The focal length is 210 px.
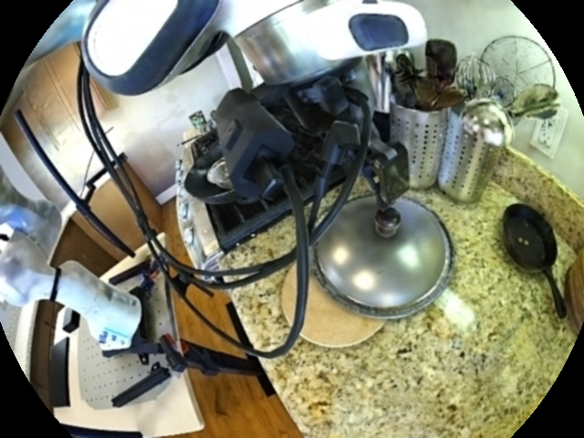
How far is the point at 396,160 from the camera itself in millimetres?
142

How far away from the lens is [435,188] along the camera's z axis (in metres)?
0.40

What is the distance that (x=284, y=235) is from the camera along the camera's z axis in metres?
0.42

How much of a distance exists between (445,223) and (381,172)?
11.72 inches

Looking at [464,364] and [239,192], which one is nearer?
[239,192]

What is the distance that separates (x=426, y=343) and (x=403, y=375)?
0.06m

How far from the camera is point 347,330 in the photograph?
0.27 meters

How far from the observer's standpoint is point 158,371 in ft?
1.10

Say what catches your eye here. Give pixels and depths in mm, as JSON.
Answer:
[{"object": "metal ladle", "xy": [492, 128], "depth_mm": 155}, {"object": "whisk", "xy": [469, 57], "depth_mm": 184}, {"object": "silver utensil holder", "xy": [454, 129], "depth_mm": 277}, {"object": "small black pan", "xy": [530, 234], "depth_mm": 238}]

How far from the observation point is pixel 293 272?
1.158ft

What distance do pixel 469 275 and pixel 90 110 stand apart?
20.50 inches

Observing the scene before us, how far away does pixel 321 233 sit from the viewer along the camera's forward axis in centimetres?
11.1

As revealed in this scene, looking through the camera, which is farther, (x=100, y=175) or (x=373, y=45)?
(x=100, y=175)

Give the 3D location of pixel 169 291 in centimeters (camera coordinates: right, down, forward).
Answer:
(-35.7, 21.1, 52.5)

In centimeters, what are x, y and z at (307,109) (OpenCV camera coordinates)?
(1.1, -8.2, 14.5)

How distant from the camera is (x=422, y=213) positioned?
345 millimetres

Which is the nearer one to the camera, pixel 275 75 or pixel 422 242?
pixel 275 75

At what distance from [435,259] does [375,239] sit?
0.11m
